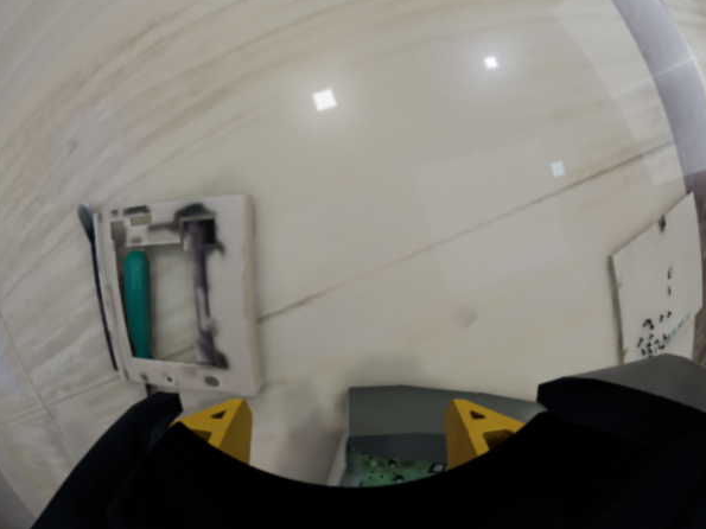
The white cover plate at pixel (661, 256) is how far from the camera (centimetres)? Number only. 20.2
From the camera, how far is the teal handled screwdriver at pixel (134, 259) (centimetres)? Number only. 18.7
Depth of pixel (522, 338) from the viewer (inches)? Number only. 8.6
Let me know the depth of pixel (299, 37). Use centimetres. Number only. 18.3
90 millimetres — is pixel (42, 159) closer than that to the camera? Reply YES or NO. NO
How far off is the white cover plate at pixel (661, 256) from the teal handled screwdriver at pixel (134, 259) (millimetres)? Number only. 455
